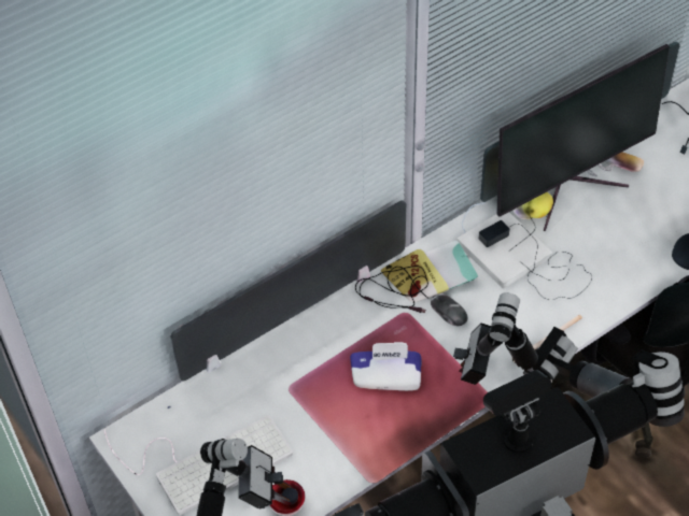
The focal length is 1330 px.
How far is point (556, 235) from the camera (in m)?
4.13
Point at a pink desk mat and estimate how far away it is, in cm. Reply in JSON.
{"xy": [393, 418], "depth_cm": 373.5}
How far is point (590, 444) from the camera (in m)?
3.16
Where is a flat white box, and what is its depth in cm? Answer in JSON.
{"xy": [503, 269], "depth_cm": 401.8}
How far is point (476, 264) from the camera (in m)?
4.07
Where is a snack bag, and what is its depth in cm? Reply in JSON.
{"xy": [430, 290], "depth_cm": 399.0}
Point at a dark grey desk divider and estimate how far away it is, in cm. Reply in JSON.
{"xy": [299, 286], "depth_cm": 385.5}
